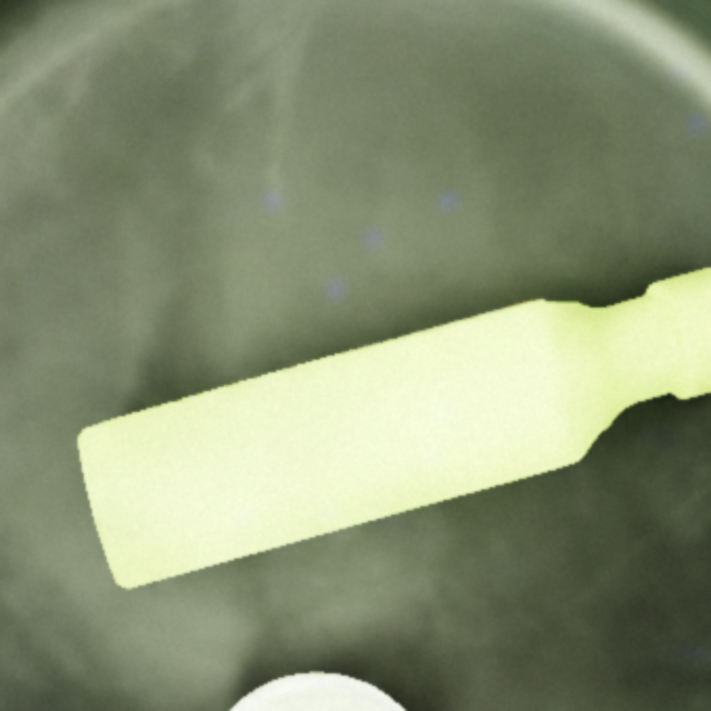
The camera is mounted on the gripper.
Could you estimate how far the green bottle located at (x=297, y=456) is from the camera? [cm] 19.5 centimetres.
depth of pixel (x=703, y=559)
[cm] 24.0 centimetres.
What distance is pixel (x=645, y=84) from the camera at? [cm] 23.7 centimetres.
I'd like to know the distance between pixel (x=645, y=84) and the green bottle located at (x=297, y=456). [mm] 104 millimetres.
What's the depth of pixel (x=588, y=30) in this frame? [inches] 9.3 inches.
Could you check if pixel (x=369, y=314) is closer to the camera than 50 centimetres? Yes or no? Yes.
